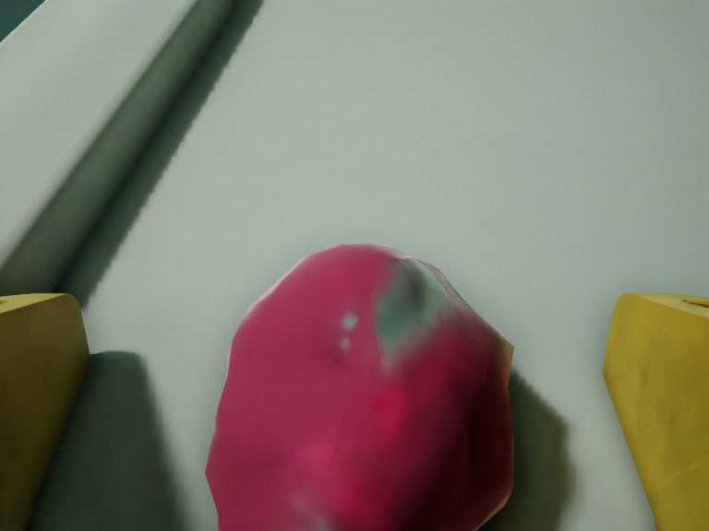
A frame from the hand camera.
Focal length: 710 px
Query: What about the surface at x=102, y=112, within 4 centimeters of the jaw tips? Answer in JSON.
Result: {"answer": false}
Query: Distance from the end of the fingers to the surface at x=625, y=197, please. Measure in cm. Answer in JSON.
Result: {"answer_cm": 6.0}
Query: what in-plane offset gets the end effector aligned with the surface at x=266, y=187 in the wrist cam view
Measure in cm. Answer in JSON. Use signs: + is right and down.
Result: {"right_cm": -1.4, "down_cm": -0.8}
